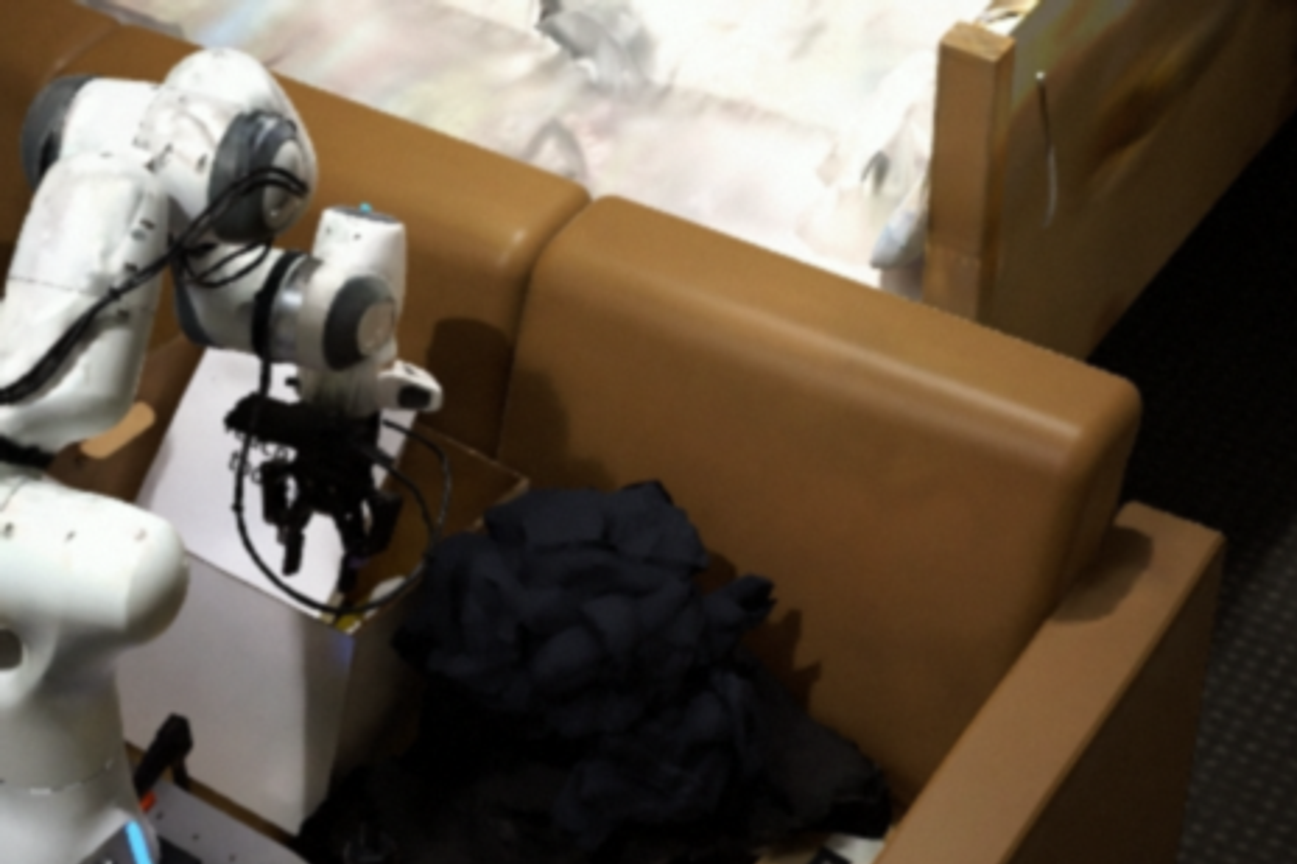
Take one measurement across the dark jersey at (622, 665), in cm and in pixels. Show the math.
Physical size ~ 35.9 cm
Endpoints: (486, 534), (766, 805)
Apparent size = sqrt((766 - 486)**2 + (805 - 534)**2) = 390 px
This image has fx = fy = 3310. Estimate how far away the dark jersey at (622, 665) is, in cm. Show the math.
Distance from the camera = focal length * physical size / apparent size = 3310 * 35.9 / 390 = 304.7 cm
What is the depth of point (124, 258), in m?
2.397
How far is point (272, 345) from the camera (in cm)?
287.0
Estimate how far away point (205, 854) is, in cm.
269.8
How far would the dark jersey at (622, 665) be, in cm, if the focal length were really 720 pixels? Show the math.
Distance from the camera = focal length * physical size / apparent size = 720 * 35.9 / 390 = 66.3 cm
